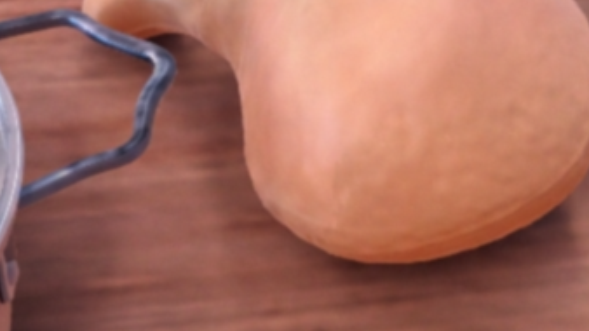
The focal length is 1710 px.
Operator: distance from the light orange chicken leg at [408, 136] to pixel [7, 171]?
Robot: around 48 millimetres
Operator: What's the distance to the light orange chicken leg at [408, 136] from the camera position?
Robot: around 206 millimetres
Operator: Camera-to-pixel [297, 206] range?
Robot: around 215 millimetres
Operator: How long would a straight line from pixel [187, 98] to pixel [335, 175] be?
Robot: around 57 millimetres
